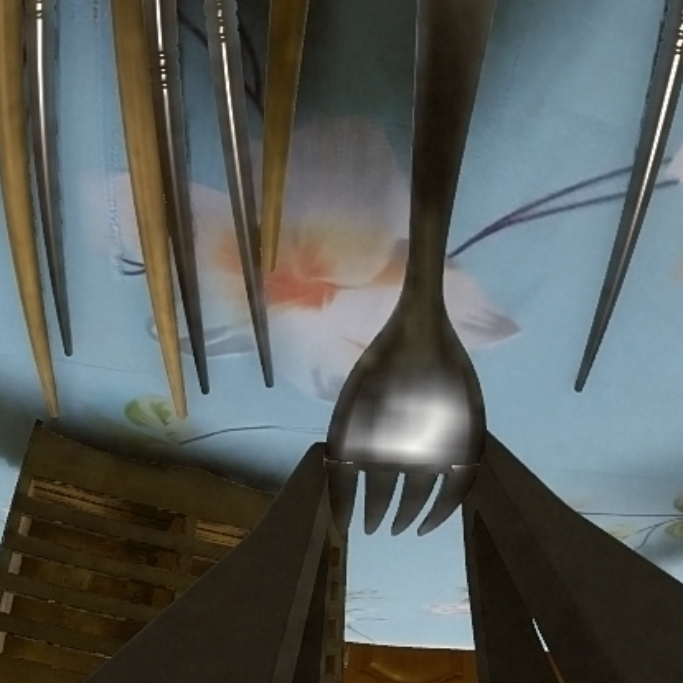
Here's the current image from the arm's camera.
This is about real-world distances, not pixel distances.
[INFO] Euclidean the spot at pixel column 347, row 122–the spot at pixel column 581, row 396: 129mm.
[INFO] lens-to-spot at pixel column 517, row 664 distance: 87mm.
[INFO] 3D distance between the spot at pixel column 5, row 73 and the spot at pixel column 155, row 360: 112mm.
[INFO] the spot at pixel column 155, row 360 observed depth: 208mm.
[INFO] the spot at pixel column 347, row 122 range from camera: 134mm.
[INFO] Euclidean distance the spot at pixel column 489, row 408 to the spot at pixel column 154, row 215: 130mm.
